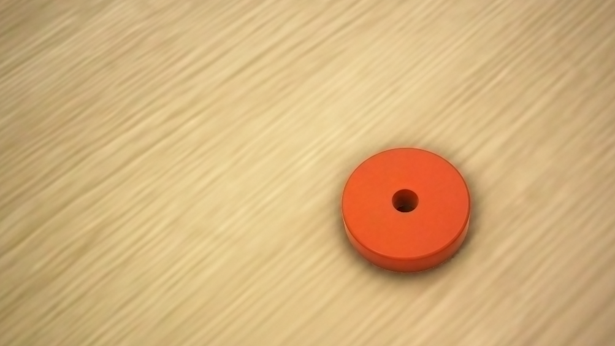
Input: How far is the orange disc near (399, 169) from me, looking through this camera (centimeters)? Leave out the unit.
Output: 21.2
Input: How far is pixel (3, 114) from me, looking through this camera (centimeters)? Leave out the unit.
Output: 25.6
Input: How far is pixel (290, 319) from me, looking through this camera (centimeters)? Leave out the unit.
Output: 20.5
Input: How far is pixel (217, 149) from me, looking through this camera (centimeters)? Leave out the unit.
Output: 23.7
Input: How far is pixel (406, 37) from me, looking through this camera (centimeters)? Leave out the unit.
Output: 24.9
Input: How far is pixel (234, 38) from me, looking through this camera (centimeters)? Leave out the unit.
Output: 25.9
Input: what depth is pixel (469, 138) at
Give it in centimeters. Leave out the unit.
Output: 22.6
